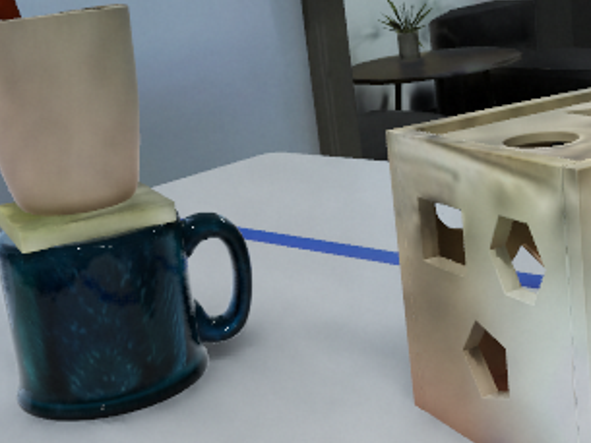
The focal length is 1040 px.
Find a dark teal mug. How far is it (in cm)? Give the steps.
Position in the image: (82, 353)
Edge pixels: (10, 330), (251, 301)
Span in pixels = √((251 - 10)² + (330 - 301)²) = 243 px
Physical span ≈ 12.8 cm
Depth = focal length × physical span / span in pixels = 1040 × 12.8 / 243 = 54.8 cm
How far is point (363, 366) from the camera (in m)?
0.57
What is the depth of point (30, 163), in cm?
52.2
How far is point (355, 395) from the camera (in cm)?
53.8
